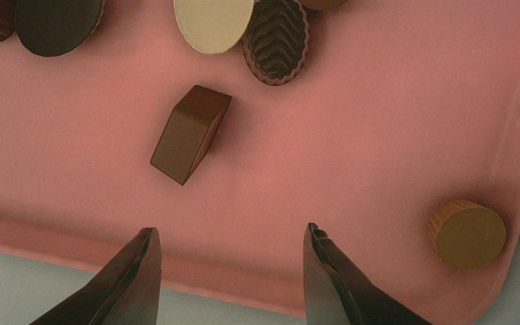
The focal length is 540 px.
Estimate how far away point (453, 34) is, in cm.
20.8
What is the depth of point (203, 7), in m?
0.194
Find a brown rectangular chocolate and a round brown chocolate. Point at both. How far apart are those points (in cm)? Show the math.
Brown rectangular chocolate: pixel (181, 162), depth: about 19.4 cm
Round brown chocolate: pixel (456, 232), depth: about 20.3 cm
Offset across the image: about 10.5 cm
Depth offset = 20.3 - 19.4 = 0.9 cm
Total distance = sqrt(offset across the image^2 + depth offset^2) = sqrt(10.5^2 + 0.9^2) = 10.5 cm
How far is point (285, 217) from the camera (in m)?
0.221
